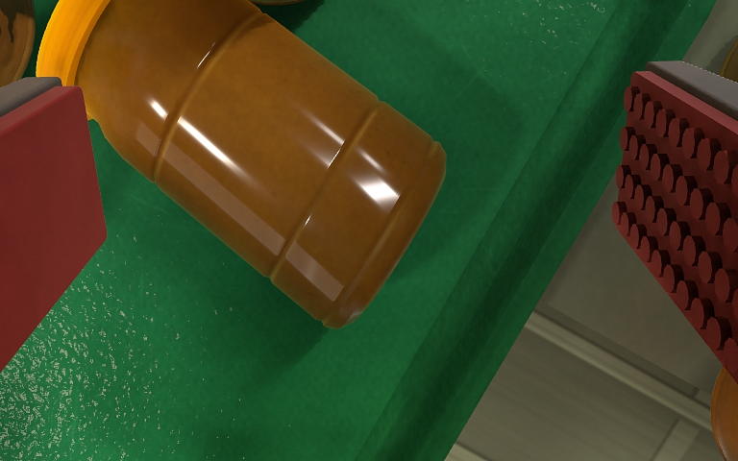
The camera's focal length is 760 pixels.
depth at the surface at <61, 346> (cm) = 26.3
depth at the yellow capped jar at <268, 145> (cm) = 19.7
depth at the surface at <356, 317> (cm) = 21.6
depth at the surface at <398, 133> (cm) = 21.0
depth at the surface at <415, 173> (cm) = 20.5
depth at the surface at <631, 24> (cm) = 24.1
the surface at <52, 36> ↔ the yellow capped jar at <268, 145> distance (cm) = 6.2
